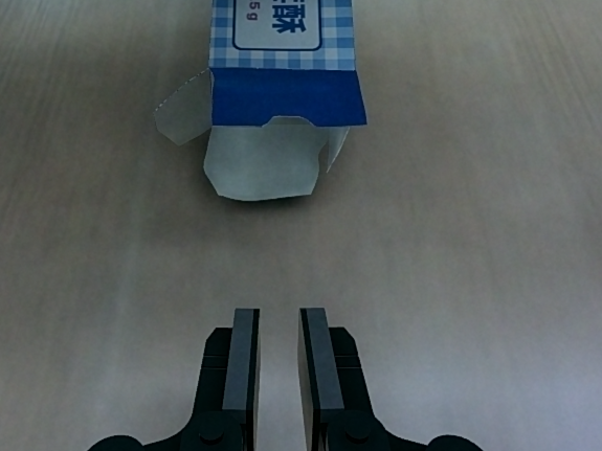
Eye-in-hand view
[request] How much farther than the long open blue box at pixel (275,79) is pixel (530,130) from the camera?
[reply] 0.076 m
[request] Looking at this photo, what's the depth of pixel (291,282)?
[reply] 0.216 m
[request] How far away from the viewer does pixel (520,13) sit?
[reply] 0.307 m
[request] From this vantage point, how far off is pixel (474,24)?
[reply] 0.300 m
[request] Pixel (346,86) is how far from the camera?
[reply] 0.185 m
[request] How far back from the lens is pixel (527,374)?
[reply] 0.203 m
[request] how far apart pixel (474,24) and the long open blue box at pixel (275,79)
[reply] 0.167 m
